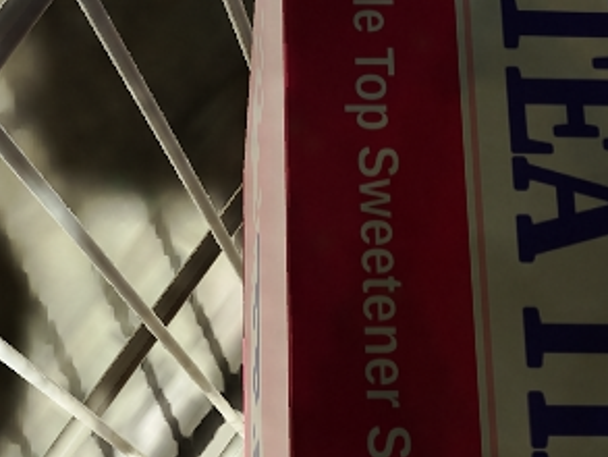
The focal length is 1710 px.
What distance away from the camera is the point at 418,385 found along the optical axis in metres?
0.152

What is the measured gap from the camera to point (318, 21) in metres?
0.168

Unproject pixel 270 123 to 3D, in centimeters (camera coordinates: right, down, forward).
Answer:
(-0.4, -1.1, 18.7)

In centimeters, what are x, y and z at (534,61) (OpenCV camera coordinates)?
(2.2, -1.6, 16.7)

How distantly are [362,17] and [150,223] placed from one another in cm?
41.4

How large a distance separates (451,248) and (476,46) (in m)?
0.022

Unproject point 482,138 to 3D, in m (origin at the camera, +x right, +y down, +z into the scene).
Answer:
(0.017, -0.009, 0.163)

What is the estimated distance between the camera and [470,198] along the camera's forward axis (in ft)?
0.527

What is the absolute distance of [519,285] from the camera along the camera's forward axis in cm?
15.7

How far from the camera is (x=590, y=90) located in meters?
0.166

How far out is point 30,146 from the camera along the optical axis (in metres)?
0.591

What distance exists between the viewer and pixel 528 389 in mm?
153

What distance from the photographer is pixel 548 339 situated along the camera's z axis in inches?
6.10

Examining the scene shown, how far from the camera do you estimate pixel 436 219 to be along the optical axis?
0.523ft

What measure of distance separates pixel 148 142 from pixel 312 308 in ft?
1.429
